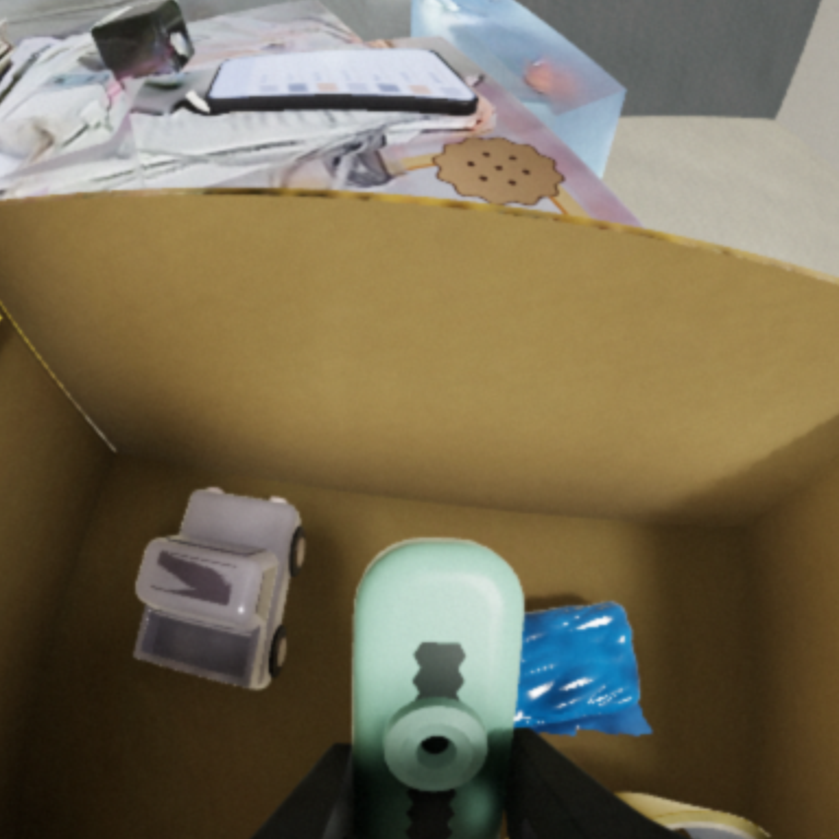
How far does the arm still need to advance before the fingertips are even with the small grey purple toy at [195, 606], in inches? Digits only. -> 1.7
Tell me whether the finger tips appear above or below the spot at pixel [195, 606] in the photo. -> below
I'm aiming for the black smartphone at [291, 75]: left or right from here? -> left
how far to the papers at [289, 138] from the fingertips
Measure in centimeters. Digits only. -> 29.1
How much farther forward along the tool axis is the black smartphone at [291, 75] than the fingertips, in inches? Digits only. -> 10.2
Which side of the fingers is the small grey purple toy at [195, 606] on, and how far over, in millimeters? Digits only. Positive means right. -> -54
